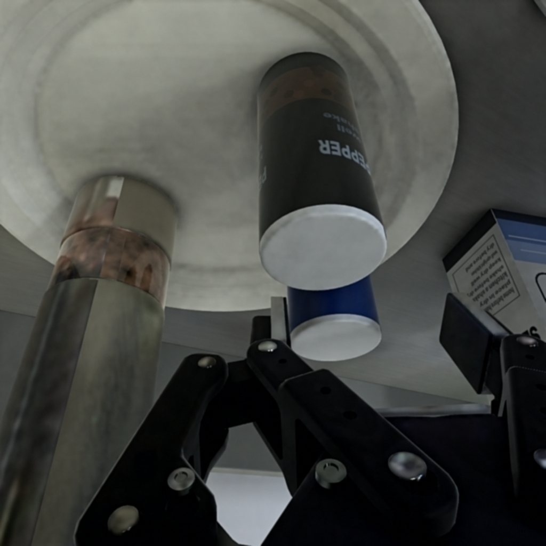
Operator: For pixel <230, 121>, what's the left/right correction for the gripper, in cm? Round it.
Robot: Estimate: 5 cm left.
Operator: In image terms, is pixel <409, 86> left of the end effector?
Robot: No
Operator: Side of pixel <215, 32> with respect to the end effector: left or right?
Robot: Left.
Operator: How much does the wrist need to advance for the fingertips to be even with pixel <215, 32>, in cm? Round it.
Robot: Estimated 3 cm.
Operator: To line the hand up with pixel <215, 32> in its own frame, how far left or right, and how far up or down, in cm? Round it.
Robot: It's 6 cm left and 10 cm up.
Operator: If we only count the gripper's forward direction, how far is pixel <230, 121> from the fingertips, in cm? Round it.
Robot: 5 cm ahead.
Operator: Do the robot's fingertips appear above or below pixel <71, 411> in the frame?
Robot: In the frame, the robot's fingertips are above pixel <71, 411>.
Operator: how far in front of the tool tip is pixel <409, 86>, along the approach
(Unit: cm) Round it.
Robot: About 3 cm, forward only.
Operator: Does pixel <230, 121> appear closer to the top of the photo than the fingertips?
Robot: Yes.
